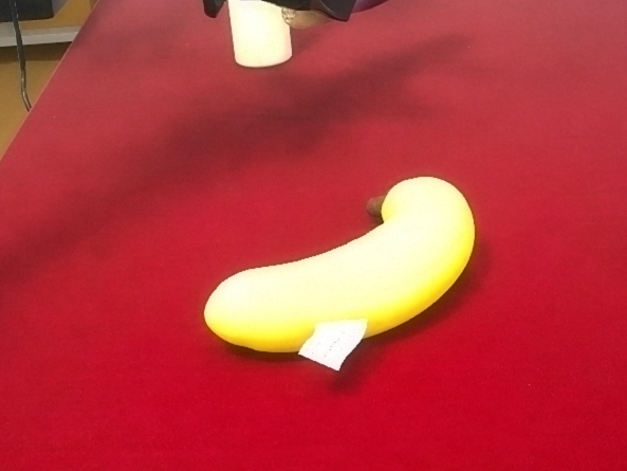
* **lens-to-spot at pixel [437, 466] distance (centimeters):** 54.7
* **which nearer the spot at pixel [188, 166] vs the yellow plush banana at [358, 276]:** yellow plush banana at [358, 276]
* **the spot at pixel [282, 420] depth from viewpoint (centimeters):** 58.8
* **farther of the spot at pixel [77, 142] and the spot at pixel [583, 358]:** spot at pixel [77, 142]
